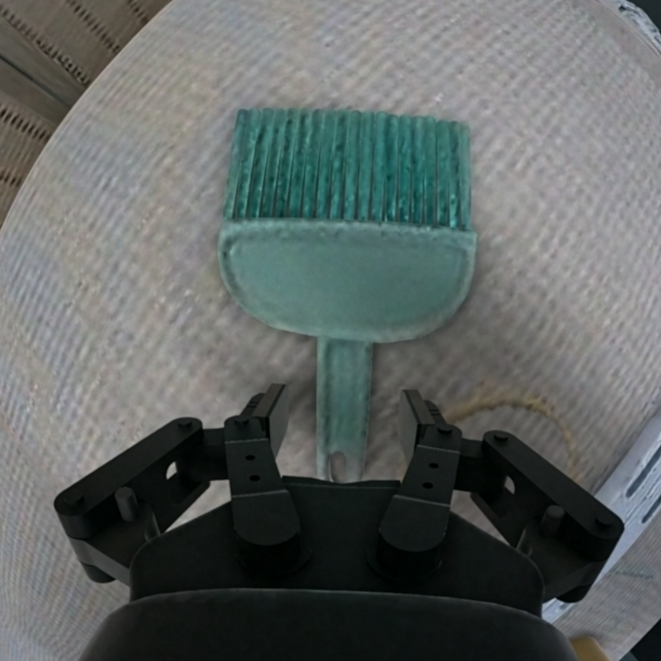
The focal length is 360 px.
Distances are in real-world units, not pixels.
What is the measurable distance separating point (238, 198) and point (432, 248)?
0.309 ft

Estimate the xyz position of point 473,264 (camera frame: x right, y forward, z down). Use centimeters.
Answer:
(6.6, 15.3, -3.0)

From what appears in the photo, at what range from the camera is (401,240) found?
0.510 ft

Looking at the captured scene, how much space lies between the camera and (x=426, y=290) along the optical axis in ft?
0.513

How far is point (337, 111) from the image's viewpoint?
0.155 meters

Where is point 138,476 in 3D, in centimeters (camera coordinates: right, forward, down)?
(-5.0, 7.8, 3.8)

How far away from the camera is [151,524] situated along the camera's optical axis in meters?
0.071

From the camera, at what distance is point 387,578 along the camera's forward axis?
53 mm

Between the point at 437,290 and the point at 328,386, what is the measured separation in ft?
0.217

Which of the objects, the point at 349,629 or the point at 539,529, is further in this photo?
the point at 539,529

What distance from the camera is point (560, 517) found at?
63mm

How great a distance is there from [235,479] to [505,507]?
83 millimetres

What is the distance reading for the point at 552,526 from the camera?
0.210ft

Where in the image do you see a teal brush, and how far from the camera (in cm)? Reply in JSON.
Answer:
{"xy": [296, 271], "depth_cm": 15.8}

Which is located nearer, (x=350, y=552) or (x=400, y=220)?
(x=350, y=552)

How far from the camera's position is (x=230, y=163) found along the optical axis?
0.158m

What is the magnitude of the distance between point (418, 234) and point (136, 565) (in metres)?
0.157

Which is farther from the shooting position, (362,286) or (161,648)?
(362,286)

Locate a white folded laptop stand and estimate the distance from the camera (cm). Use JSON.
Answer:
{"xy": [652, 469], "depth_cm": 15.1}
